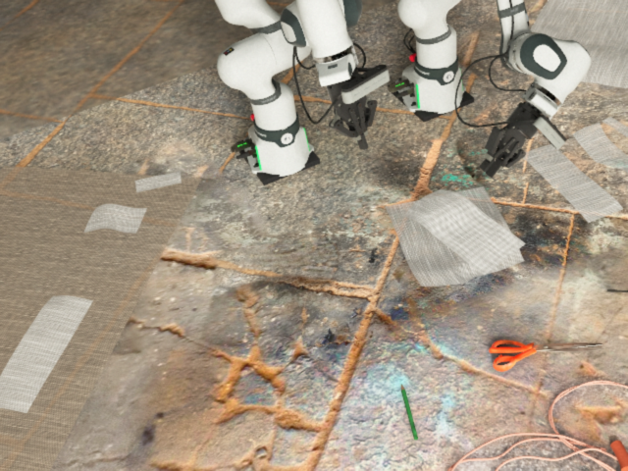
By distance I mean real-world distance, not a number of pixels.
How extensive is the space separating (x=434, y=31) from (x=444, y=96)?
219 millimetres

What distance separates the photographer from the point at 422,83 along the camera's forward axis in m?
2.399

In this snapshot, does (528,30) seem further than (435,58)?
No

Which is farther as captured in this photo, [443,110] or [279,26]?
[443,110]

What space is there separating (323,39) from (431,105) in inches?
29.70

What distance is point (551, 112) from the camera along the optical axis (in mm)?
1962

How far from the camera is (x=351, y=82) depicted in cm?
174.6

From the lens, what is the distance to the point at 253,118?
2.301 m

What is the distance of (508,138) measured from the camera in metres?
2.035

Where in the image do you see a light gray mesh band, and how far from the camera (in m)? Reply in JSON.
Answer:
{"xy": [36, 366], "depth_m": 1.906}

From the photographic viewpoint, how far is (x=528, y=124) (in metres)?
2.016

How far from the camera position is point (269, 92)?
7.008ft

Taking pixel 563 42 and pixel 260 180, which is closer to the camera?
pixel 563 42

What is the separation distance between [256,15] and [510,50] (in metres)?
0.618

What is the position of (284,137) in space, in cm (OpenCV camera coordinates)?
(-7.8, -25.5, 223.6)

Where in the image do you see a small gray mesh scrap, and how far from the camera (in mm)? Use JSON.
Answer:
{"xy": [146, 183], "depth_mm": 2360}

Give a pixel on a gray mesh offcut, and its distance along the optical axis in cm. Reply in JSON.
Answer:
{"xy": [596, 139], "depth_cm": 225.7}

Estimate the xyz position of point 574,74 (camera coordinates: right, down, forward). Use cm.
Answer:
(60.7, -37.6, 199.3)

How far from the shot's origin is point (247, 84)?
209.7cm

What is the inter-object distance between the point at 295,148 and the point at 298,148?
0.040 ft
